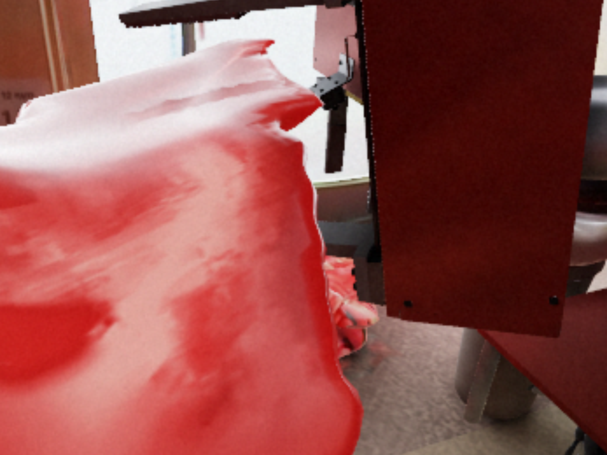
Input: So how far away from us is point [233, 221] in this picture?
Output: The camera is 16.6cm from point [233, 221].
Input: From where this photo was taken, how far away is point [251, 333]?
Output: Looks like 14.1cm.
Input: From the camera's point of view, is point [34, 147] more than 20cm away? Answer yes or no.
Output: yes
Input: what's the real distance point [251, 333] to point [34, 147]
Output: Roughly 17.5cm in a straight line.
